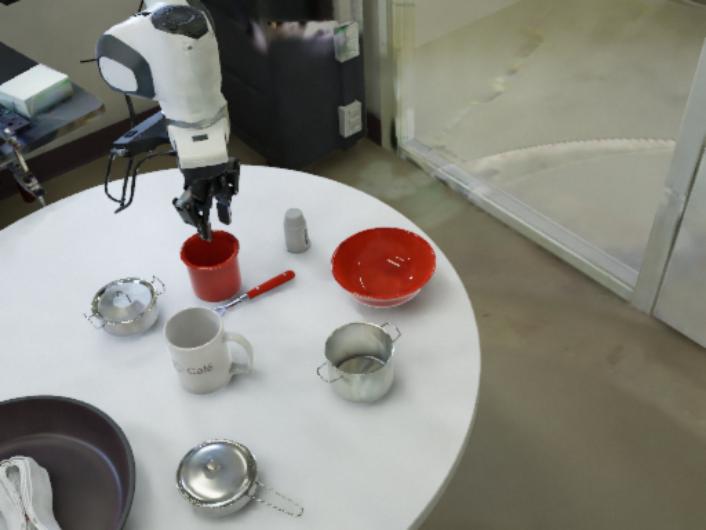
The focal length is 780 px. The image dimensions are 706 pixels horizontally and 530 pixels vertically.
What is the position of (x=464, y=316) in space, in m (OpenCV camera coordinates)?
(0.169, 0.079, 1.180)

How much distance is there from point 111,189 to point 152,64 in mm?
512

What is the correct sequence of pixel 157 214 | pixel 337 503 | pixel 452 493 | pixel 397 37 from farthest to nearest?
1. pixel 397 37
2. pixel 452 493
3. pixel 157 214
4. pixel 337 503

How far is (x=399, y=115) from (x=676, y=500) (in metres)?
1.50

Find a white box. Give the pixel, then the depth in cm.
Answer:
(37, 84), 145.8 cm

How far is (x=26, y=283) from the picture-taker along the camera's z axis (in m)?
1.28

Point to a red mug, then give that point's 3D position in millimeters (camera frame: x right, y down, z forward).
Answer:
(221, 272), at (-201, 12, 1184)

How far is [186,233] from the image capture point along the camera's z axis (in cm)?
135.5

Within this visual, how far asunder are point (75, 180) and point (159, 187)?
1.45 metres

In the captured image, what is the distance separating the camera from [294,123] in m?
2.48

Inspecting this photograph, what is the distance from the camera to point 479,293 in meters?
2.25

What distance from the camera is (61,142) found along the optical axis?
2736 millimetres

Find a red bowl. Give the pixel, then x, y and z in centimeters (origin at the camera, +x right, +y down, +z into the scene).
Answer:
(392, 269), at (6.3, 0.8, 125.4)

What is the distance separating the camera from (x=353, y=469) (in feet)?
3.26

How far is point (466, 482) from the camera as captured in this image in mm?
1800

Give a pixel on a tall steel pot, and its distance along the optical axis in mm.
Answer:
(348,362), 1124 mm

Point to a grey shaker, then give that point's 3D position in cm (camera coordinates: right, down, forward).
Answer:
(291, 243), at (-10.2, -3.5, 129.0)

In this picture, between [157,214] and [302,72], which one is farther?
[302,72]

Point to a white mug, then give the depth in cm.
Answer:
[193, 363], 104.5 cm

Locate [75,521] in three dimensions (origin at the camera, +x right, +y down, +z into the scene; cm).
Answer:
(-34.1, 31.4, 95.3)

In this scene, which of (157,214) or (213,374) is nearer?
(213,374)

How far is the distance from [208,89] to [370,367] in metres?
0.45

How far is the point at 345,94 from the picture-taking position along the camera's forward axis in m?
2.55
